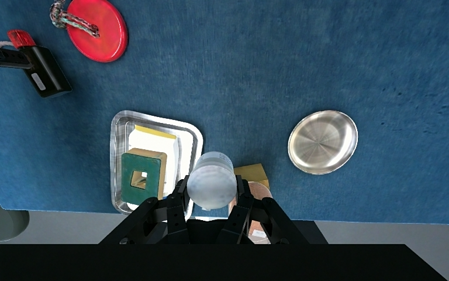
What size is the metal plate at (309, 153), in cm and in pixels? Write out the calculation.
True size: about 13.7 cm
Opposite edges: (297, 167), (348, 116)
Size in pixels = sqrt((348 - 297)^2 + (167 - 116)^2) = 72 px
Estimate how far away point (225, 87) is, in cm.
30.5
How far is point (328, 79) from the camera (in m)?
0.298
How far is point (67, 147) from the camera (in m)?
0.350
